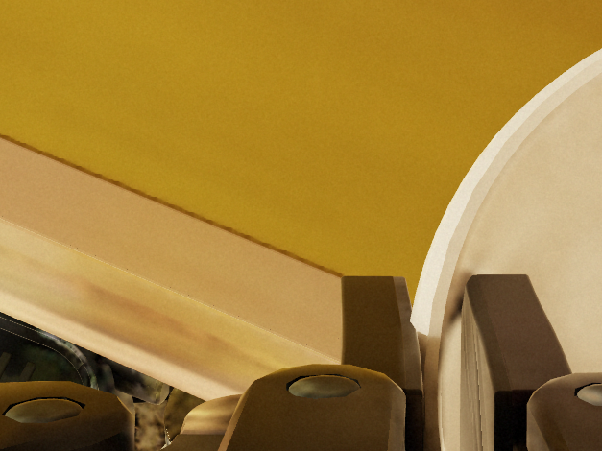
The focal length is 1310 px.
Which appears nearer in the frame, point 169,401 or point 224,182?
point 224,182

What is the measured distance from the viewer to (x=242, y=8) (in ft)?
0.940

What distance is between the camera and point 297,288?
247 millimetres

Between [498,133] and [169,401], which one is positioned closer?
[498,133]

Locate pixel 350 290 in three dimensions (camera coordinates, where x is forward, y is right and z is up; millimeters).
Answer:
(130, 5, -6)

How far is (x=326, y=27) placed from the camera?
0.285 metres

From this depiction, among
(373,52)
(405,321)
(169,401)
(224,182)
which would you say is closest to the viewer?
(405,321)

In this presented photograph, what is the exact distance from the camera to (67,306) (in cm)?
27.0

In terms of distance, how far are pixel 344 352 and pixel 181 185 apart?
153 millimetres

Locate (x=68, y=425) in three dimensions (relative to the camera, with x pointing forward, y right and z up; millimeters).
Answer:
(86, -15, -13)

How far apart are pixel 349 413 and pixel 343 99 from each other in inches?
7.47

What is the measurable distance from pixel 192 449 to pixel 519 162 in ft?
0.165

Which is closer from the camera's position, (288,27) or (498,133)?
(498,133)

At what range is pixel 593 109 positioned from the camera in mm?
140

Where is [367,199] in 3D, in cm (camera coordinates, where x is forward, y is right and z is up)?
(26.1, 1.3, 0.5)

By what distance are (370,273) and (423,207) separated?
19mm

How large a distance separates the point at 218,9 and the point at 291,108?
1.22 inches

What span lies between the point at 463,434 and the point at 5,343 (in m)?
0.596

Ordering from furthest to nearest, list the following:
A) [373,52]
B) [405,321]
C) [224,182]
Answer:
1. [373,52]
2. [224,182]
3. [405,321]

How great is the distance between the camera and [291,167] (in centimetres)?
26.5

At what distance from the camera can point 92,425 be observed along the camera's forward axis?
86mm

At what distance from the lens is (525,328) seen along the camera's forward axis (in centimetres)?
11.8

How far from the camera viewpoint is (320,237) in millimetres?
256
